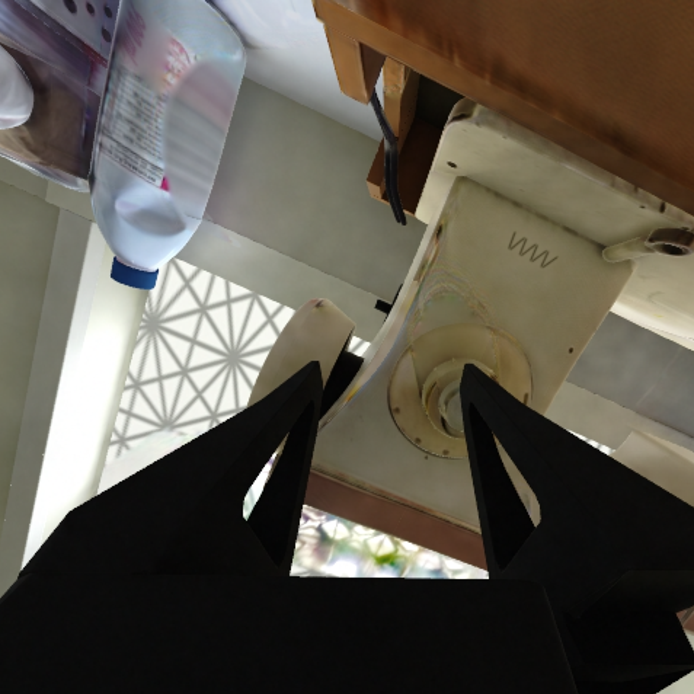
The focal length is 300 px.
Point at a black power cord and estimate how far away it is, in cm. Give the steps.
Location: (392, 173)
Opposite edges: (379, 100), (402, 225)
Size in pixels = √((402 - 379)² + (225 - 100)²) = 127 px
Actual size ≈ 7.8 cm
Distance = focal length · actual size / size in pixels = 300 · 7.8 / 127 = 18.4 cm
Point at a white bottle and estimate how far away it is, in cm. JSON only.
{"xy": [168, 112], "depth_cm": 23.5}
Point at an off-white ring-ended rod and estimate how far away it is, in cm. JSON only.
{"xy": [667, 237], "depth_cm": 10.7}
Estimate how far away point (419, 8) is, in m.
0.08
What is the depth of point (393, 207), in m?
0.21
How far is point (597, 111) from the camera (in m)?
0.08
